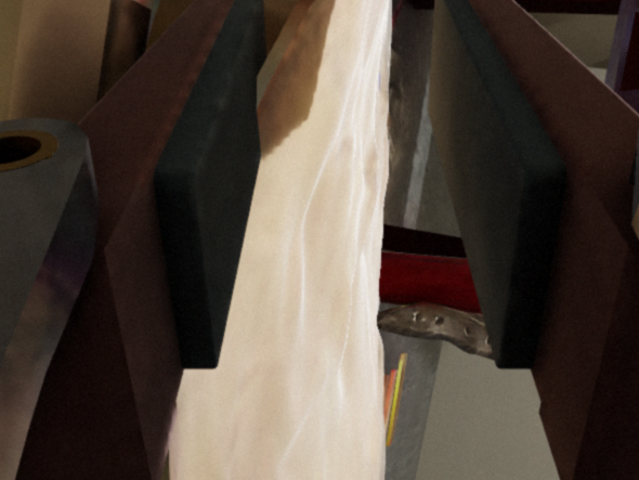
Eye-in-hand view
Depth reading at the spot at (362,3)? roughly 117 mm
From where this photo was taken, how far away is the spot at (467,9)? roughly 91 mm
Estimate how far from the lens the spot at (401,313) is. roughly 786 mm
